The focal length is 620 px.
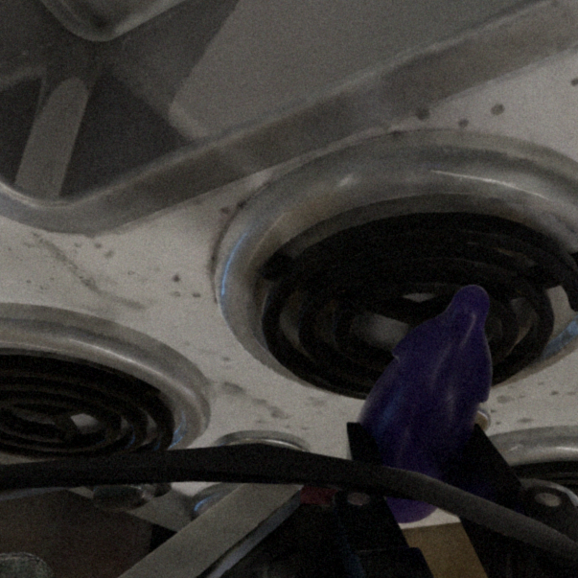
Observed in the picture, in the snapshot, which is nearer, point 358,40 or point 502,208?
point 358,40

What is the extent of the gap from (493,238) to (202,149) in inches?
3.10

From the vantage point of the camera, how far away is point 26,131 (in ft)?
0.604

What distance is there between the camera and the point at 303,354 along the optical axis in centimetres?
23.4

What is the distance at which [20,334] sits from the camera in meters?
0.222

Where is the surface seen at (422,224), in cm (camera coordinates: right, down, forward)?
(3.5, -1.7, 16.0)

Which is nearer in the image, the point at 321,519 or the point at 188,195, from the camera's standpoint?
the point at 321,519

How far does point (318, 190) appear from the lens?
0.529 feet

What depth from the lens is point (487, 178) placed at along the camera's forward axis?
15.3 cm

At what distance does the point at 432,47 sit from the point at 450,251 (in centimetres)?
5.6

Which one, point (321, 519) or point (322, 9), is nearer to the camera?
point (321, 519)

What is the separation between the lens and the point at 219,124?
0.160m

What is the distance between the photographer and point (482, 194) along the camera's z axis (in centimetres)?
15.7

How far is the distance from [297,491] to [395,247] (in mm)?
81

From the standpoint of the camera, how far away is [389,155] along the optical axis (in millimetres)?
154

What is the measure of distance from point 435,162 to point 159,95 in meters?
0.082

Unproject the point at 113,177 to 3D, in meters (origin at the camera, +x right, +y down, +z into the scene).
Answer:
(-0.048, -0.030, 0.173)
